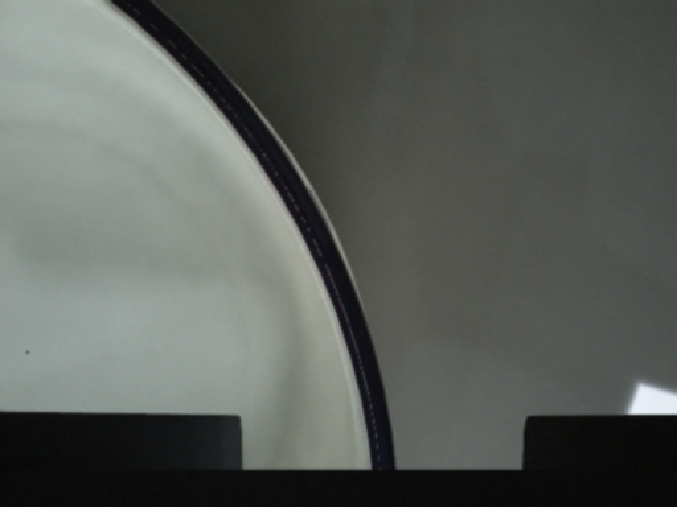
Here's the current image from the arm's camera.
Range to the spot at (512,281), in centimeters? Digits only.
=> 15.4
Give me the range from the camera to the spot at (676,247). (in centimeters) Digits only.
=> 15.0
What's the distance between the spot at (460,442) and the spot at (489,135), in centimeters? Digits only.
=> 6.1
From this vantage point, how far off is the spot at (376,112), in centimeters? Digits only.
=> 15.2
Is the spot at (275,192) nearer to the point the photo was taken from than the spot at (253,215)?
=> yes
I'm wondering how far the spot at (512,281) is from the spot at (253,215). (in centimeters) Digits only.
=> 5.1
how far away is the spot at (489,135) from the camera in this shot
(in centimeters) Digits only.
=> 15.1
